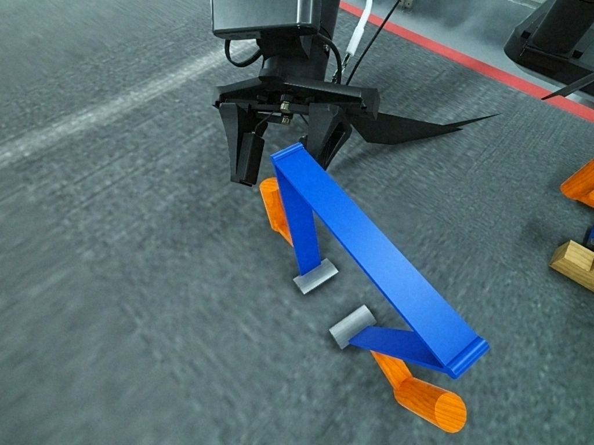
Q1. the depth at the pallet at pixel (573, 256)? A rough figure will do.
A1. 30cm.

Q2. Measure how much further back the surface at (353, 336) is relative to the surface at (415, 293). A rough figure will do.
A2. 11cm.

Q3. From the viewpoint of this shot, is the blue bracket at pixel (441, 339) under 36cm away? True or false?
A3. True.

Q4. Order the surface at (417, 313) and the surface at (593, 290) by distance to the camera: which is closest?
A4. The surface at (417, 313).

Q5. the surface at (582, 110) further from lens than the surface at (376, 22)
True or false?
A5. False.

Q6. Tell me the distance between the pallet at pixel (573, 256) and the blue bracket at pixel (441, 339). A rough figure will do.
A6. 25cm.

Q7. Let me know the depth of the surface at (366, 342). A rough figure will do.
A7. 23cm.

